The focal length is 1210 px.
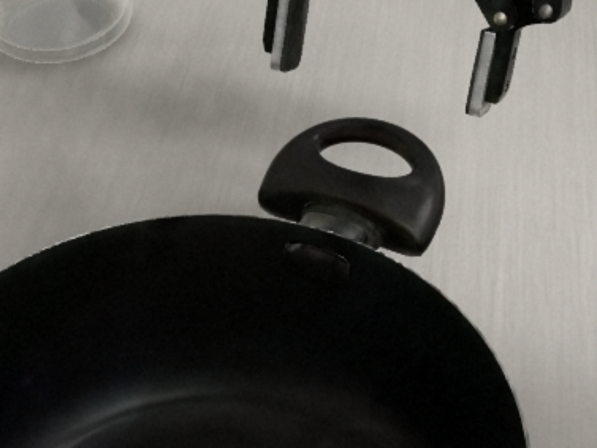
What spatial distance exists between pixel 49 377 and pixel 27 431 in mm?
26

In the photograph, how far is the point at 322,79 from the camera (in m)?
0.763

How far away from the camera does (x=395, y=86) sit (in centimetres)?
75.6

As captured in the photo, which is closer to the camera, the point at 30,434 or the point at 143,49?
the point at 30,434

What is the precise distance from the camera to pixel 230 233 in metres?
0.522

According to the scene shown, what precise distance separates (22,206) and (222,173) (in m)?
0.116

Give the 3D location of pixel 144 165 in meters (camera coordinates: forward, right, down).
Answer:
(0.707, -0.090, -0.034)

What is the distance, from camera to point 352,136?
0.550 m

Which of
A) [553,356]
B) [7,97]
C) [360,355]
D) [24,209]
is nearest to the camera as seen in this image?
[360,355]

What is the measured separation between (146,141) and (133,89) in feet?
0.178

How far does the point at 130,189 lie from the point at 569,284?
24.9 cm

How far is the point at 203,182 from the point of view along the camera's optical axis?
0.694 metres

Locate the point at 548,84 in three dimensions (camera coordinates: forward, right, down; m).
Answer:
(0.752, 0.155, -0.086)

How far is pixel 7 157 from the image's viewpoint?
71.5cm

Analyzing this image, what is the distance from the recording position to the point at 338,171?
1.738 feet

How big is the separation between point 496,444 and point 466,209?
221 mm

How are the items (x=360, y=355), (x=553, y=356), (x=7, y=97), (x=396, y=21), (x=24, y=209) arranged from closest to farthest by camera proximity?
(x=360, y=355) → (x=553, y=356) → (x=24, y=209) → (x=7, y=97) → (x=396, y=21)

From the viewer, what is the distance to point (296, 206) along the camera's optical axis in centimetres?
53.5

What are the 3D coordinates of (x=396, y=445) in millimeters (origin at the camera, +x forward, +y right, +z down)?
(545, 44, 99)

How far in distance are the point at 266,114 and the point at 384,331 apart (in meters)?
0.249

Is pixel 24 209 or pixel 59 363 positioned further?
pixel 24 209

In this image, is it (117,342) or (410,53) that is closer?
(117,342)

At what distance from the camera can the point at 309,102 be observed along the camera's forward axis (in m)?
0.747
